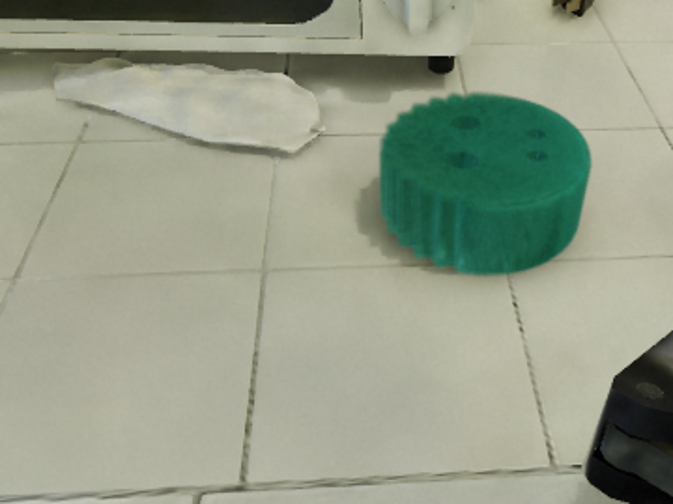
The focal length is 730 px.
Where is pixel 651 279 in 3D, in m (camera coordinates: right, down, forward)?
(0.148, 0.013, 0.325)

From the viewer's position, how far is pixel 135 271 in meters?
0.351

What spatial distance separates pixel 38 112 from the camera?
461 millimetres

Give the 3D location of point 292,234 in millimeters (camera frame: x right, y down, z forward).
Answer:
(-18, -8, 364)

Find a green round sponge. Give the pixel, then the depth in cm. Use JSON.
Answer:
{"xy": [470, 215], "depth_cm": 30.9}

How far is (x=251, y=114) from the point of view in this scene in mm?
423

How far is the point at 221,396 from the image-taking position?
292 millimetres

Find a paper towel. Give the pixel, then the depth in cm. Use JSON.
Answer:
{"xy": [167, 90], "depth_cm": 45.5}

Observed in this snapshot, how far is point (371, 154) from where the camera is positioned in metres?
0.412

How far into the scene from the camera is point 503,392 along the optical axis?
11.13 inches

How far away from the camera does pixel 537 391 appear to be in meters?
0.283

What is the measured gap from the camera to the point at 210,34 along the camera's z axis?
1.476 feet
